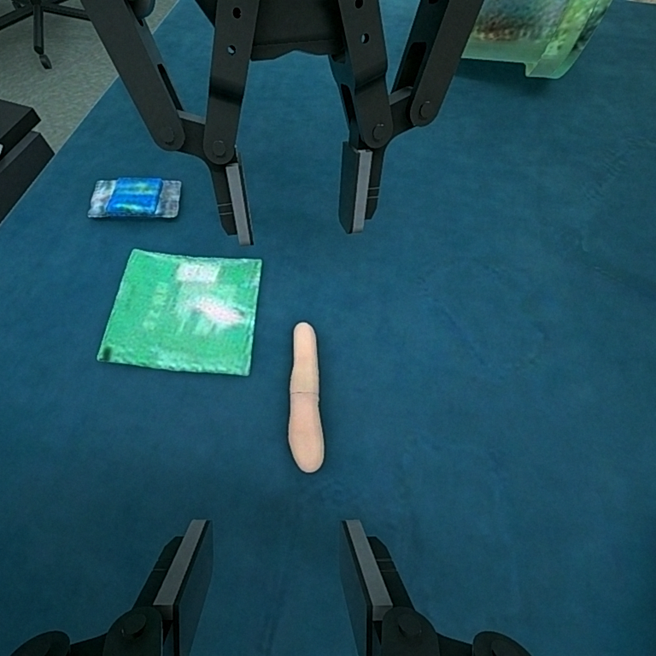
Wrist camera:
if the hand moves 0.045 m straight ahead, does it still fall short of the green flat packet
yes
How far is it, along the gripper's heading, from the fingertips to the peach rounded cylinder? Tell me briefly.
Approx. 0.092 m.
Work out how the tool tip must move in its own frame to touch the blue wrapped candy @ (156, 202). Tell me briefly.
Should be 0.097 m left, 0.171 m up and 0.150 m forward.
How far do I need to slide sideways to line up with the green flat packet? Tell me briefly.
0.067 m left.
